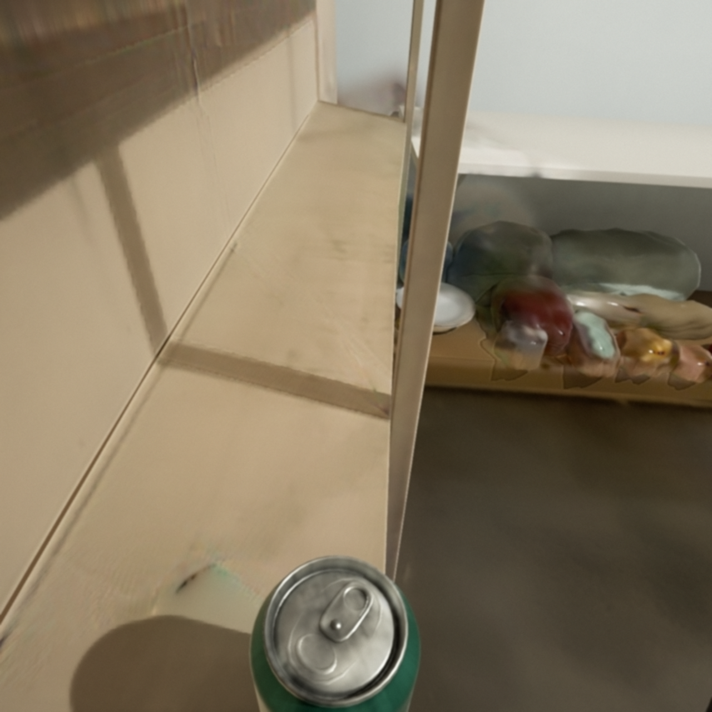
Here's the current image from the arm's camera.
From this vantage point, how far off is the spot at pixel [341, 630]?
Maybe 19.0 centimeters.
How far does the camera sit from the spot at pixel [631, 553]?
I'd say 128.7 centimeters.
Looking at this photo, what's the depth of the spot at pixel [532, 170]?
130.2 centimeters.
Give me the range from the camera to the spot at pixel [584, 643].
Depth: 111.7 centimeters.
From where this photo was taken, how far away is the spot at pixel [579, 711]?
It's about 101.7 centimeters away.
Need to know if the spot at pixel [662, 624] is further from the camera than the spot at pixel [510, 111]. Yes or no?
no
